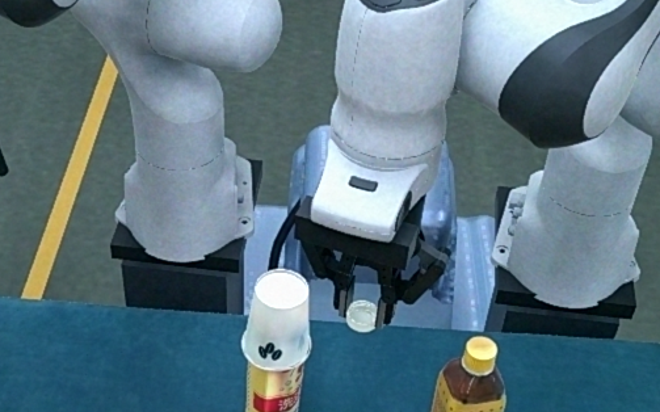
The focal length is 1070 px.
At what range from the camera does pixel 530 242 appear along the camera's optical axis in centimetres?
134.1

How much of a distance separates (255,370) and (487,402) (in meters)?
0.236

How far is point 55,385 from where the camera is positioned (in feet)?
4.049

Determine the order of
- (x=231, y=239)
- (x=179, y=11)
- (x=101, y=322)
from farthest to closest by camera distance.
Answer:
(x=231, y=239), (x=101, y=322), (x=179, y=11)

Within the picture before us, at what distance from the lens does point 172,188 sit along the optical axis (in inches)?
51.62

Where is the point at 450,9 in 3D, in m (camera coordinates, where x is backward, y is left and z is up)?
(-0.738, -0.080, 0.131)

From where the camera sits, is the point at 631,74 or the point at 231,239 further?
the point at 231,239

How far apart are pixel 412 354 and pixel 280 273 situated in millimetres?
305

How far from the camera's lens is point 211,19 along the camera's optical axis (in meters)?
1.135

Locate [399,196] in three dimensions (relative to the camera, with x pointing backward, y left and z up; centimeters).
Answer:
(-79.5, -5.1, 0.7)

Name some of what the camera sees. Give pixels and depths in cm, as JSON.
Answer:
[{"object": "paper cup", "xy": [284, 314], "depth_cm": 102.6}]

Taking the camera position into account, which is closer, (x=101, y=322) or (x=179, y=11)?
(x=179, y=11)

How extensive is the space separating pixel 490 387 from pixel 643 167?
355mm

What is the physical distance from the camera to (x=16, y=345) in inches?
50.20

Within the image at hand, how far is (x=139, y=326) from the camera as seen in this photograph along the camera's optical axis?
51.59 inches

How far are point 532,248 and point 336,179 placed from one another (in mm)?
596

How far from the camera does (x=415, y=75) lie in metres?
0.752

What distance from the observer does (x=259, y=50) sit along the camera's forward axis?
45.53 inches
